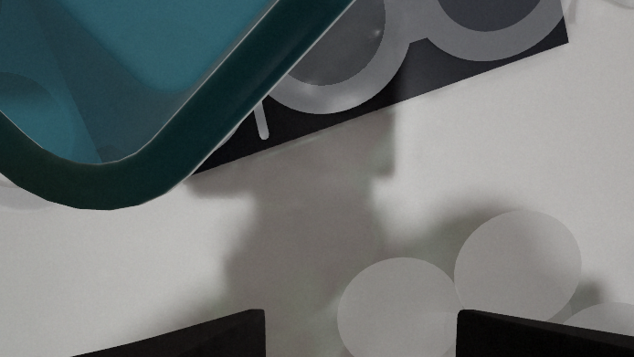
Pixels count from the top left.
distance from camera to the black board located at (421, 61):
16.0 cm
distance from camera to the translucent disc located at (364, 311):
18.3 cm
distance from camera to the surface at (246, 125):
16.4 cm
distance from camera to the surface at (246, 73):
7.8 cm
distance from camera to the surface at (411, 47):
15.8 cm
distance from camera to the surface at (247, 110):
8.0 cm
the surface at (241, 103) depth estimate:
7.9 cm
